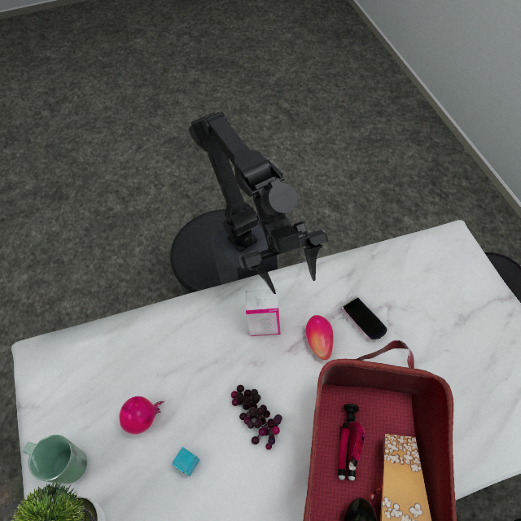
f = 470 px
the green mug_width: 4.6 inches
the pink round fruit est. width: 3.1 inches
the white paper box at (264, 311) → the green mug at (57, 454) length: 22.1 inches
